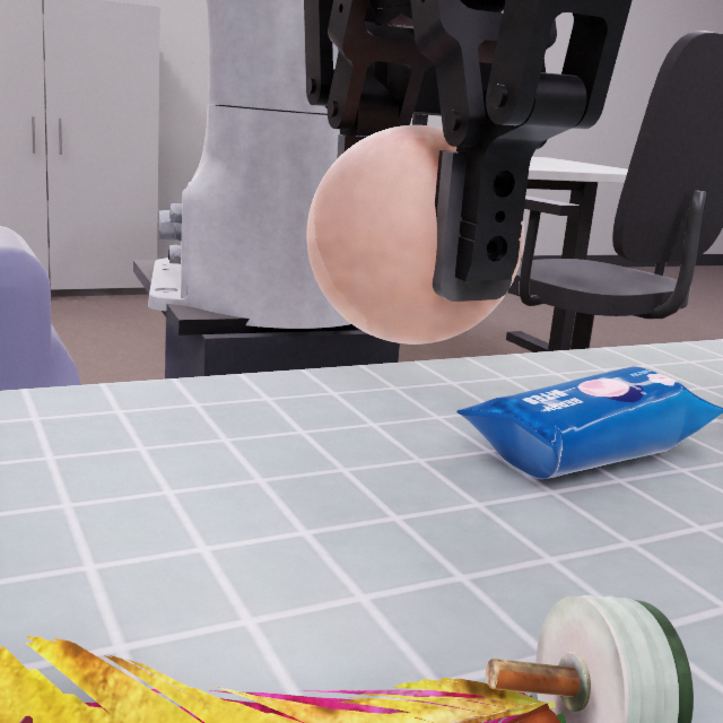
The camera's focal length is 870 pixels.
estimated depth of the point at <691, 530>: 34.6cm
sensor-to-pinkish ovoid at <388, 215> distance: 22.2cm
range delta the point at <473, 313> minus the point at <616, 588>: -6.1cm
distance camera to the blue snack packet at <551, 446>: 35.4cm
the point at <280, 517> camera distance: 32.9cm
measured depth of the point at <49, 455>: 36.6cm
